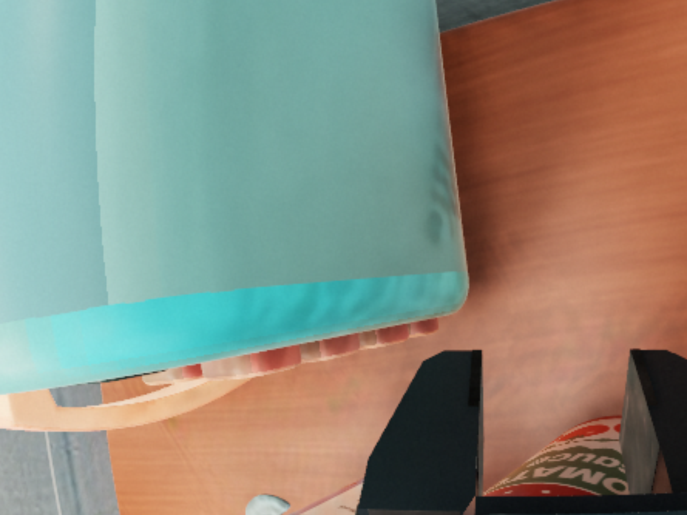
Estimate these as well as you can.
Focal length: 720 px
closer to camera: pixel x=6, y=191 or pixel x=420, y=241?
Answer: Pixel x=6, y=191.
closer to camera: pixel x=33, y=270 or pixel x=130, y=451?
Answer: Pixel x=33, y=270.
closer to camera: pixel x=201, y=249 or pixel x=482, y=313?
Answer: Pixel x=201, y=249.
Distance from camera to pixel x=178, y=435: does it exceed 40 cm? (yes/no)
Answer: No.
